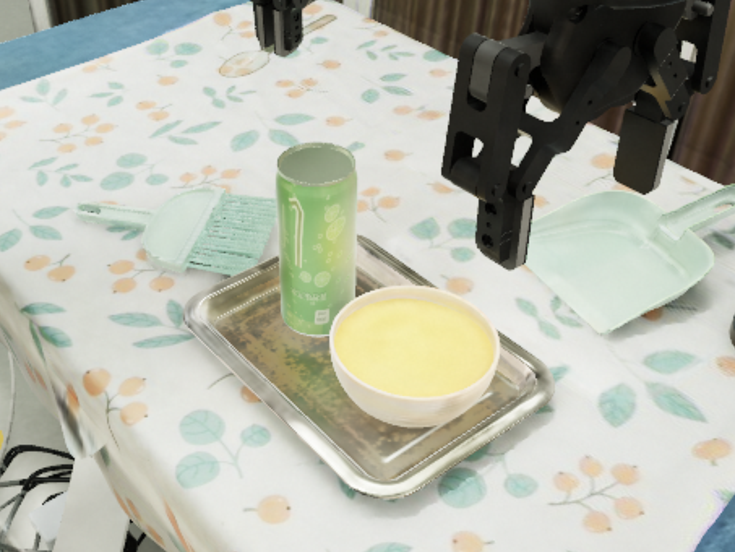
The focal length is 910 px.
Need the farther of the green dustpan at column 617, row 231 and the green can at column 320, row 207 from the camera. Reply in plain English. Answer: I think the green dustpan.
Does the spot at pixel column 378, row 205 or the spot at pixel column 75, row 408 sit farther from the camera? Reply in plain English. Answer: My answer is the spot at pixel column 378, row 205.
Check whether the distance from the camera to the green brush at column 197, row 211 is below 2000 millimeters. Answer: Yes
